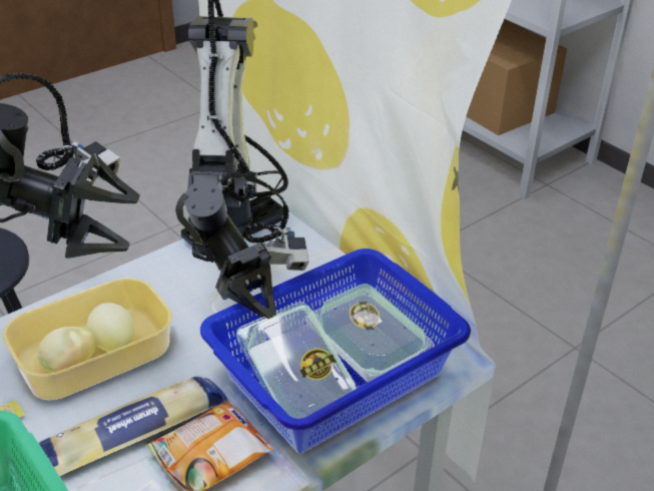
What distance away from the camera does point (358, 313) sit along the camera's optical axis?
1.410 metres

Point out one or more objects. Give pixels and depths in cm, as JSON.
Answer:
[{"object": "spaghetti pack", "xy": [120, 429], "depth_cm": 126.8}, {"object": "pale yellow-green fruit", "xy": [109, 331], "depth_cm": 140.0}, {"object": "blue basket", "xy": [374, 262], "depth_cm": 149.0}, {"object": "orange food packet", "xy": [214, 456], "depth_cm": 123.5}, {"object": "green basket", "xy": [7, 453], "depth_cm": 121.3}]

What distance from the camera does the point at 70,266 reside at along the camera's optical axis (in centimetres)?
279.8

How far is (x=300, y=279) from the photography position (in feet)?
4.696

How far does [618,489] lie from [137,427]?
1349 mm

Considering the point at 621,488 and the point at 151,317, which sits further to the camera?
the point at 621,488

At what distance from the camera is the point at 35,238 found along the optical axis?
9.533ft

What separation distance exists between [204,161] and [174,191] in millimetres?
1759

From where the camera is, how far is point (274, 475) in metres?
1.258

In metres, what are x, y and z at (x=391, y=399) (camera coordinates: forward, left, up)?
(1.354, -0.097, -0.233)

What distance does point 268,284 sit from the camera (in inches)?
53.24

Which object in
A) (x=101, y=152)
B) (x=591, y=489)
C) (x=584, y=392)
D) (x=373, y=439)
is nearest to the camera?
(x=101, y=152)

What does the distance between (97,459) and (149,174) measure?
2.043 meters

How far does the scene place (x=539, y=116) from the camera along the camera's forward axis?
2.936 meters

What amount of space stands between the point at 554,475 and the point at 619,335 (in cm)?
111.6

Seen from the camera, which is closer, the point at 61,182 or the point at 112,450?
the point at 61,182

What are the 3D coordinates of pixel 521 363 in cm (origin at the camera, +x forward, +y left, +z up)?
(248.8, -54.2, -32.8)

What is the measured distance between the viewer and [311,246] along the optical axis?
5.515 feet
